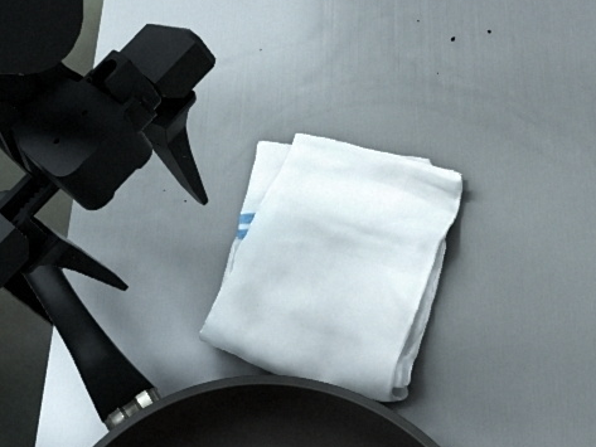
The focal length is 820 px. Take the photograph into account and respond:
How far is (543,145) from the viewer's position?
641 mm

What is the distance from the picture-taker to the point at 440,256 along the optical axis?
1.980ft

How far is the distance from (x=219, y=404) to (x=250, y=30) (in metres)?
0.35

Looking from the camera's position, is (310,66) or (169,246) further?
(310,66)

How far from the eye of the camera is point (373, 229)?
2.006 ft

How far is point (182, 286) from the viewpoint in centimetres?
63.3

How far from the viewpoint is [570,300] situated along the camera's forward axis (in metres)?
0.58

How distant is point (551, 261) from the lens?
599mm

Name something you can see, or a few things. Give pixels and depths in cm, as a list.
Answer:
- folded white towel [320,287]: 59.2 cm

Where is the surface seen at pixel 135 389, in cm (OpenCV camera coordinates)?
(-11.0, 11.3, 54.5)

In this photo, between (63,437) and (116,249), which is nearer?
(63,437)

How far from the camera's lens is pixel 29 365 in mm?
1633

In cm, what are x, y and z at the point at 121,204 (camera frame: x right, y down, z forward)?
(-14.7, -1.6, 67.5)

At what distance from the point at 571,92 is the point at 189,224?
0.32m

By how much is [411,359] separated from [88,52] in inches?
63.20

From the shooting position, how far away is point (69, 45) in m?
0.35

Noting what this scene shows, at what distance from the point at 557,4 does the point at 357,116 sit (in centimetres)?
18.7

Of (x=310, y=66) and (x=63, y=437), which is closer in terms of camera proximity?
(x=63, y=437)
